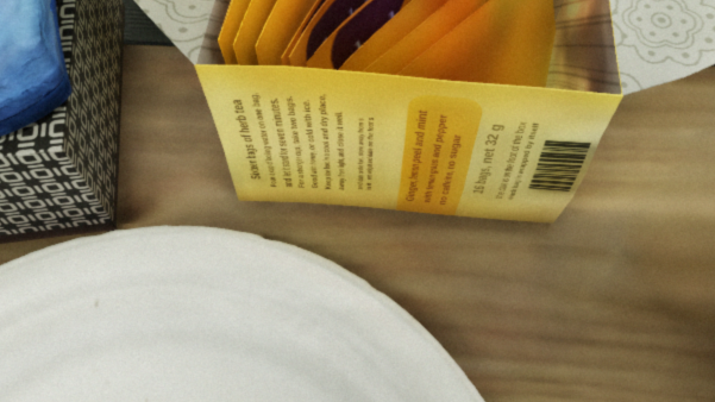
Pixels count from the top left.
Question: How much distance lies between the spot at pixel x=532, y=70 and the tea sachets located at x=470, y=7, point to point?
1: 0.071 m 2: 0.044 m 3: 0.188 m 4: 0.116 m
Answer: 2: 0.044 m

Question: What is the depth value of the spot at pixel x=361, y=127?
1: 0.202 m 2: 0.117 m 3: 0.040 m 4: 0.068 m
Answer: 1: 0.202 m

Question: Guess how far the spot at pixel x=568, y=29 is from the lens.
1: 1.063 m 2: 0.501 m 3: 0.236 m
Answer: 3: 0.236 m

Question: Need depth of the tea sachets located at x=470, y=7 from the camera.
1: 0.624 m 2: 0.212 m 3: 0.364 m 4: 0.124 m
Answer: 2: 0.212 m

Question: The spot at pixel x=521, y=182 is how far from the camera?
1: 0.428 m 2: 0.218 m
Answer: 2: 0.218 m

